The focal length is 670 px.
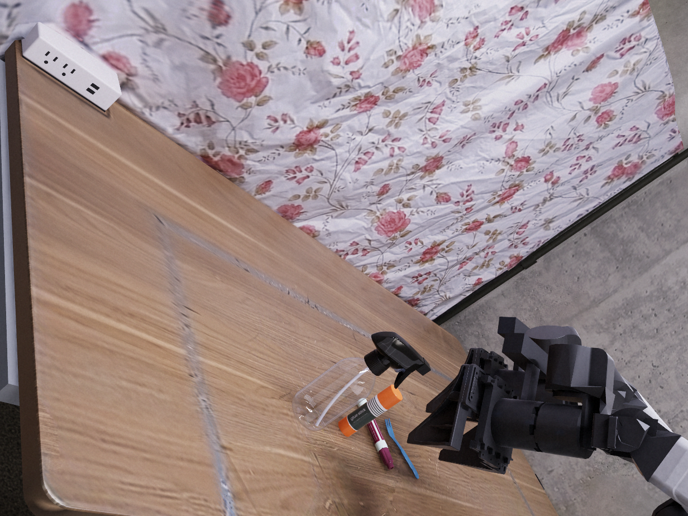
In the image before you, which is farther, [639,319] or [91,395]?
[639,319]

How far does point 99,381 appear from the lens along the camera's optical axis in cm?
63.6

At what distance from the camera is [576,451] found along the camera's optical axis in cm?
72.2

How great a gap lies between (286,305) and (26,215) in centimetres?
49.5

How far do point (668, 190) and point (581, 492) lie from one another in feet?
2.795

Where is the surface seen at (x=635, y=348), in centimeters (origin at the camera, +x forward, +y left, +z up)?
(174.5, -75.8, -23.5)

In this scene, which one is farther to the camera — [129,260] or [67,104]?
[67,104]

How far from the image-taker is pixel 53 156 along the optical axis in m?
0.829

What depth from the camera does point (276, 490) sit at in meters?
0.759

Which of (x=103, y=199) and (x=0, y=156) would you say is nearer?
(x=0, y=156)

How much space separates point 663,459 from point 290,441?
430 millimetres

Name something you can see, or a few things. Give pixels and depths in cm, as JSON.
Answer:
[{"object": "clear spray bottle", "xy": [327, 393], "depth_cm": 87.4}, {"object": "black sprayer", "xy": [401, 361], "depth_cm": 86.8}, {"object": "white box", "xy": [69, 57], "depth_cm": 95.0}, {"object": "glue stick", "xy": [353, 419], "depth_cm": 98.1}]

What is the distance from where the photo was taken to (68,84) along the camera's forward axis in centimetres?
97.7

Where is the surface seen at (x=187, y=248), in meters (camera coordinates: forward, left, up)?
(0.964, 0.225, 0.014)

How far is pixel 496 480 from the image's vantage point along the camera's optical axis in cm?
144.5

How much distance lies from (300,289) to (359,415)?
1.041 ft

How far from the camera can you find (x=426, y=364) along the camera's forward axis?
2.895ft

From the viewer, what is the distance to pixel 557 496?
5.608ft
